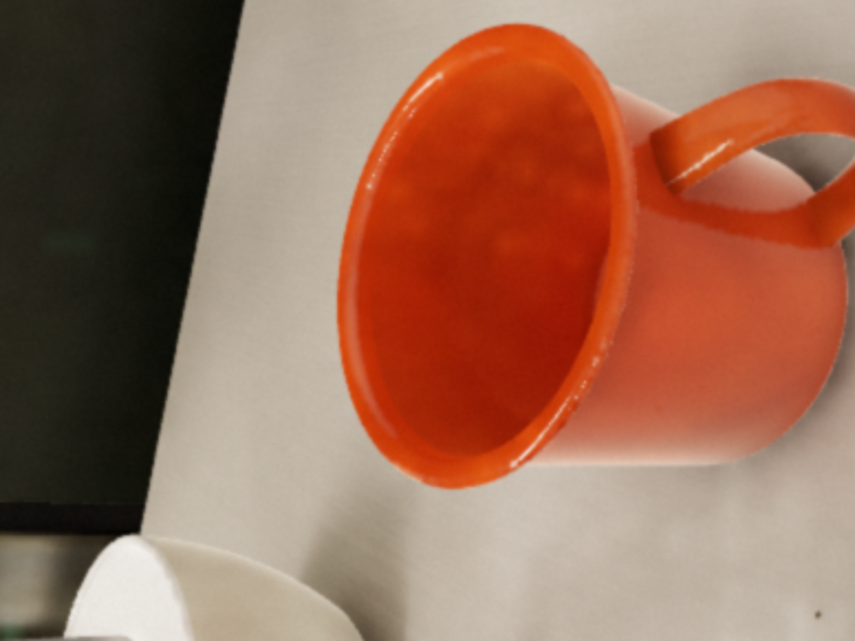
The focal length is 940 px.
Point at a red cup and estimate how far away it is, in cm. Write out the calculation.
Position in the image: (470, 360)
Endpoints: (346, 230), (846, 323)
Size in pixels = sqrt((846 - 346)^2 + (323 - 230)^2) = 509 px
Real size: about 11.3 cm
Depth = focal length * real size / size in pixels = 940 * 11.3 / 509 = 20.9 cm
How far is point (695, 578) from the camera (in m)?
0.225
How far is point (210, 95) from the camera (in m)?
0.576
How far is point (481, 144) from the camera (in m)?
0.222
